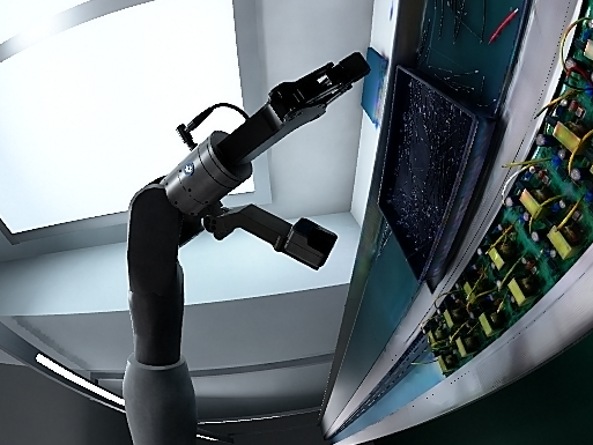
depth reading for pixel x=254, y=73 - 682mm
distance between the dark tray @ x=480, y=130 and the conveyor rail @ x=556, y=319 - 178mm
the dark tray @ x=480, y=130 depth beyond pixel x=562, y=240 - 63mm
far object pixel x=336, y=317 vs the conveyor rail @ x=556, y=319 - pixel x=336, y=317
camera proximity pixel x=413, y=366 vs pixel x=469, y=291 - pixel x=469, y=291
